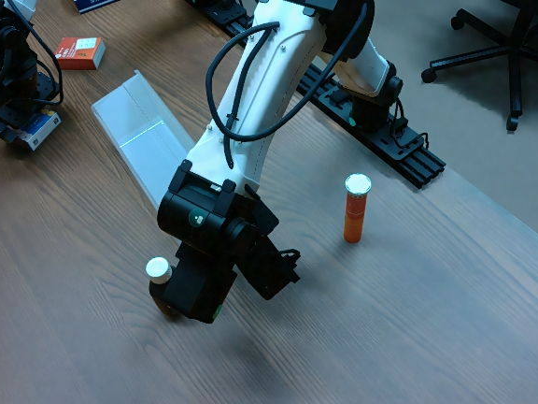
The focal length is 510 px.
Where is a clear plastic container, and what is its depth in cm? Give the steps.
Pixel: (156, 141)
Endpoints: (122, 158), (176, 118)
Apparent span = sqrt((176 - 122)^2 + (158 - 118)^2) = 67 px
Actual span: about 10.1 cm
Distance from the camera = focal length * actual span / apparent span = 510 * 10.1 / 67 = 76.9 cm
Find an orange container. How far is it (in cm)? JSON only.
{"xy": [353, 237], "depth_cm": 76.4}
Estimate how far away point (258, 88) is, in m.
0.46
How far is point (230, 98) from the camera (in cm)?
46.8
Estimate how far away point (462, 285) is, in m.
0.73
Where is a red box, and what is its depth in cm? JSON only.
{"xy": [92, 47], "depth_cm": 105.4}
